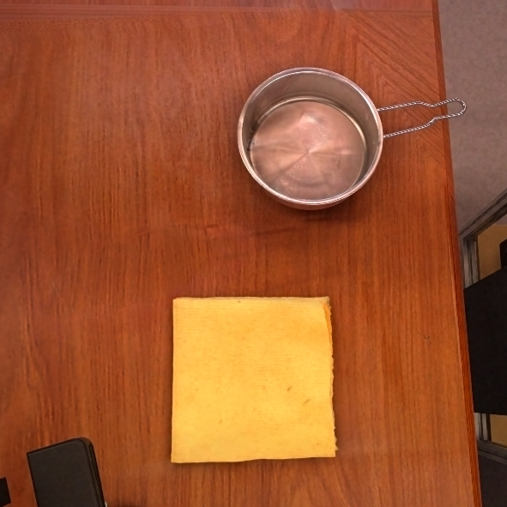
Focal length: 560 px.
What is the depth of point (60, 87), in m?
0.398
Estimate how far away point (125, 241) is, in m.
0.383
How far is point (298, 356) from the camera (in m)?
0.374
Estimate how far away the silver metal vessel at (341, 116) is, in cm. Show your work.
Physical size: about 8.5 cm
Edge pixels: (305, 66), (377, 166)
Apparent size = sqrt((377 - 305)^2 + (166 - 66)^2) = 123 px
Depth = focal length * physical size / apparent size = 560 * 8.5 / 123 = 38.7 cm
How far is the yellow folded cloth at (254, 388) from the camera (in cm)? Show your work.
Physical size: about 10.5 cm
Edge pixels: (254, 296), (255, 459)
Apparent size = sqrt((255 - 254)^2 + (459 - 296)^2) = 163 px
Depth = focal length * physical size / apparent size = 560 * 10.5 / 163 = 36.1 cm
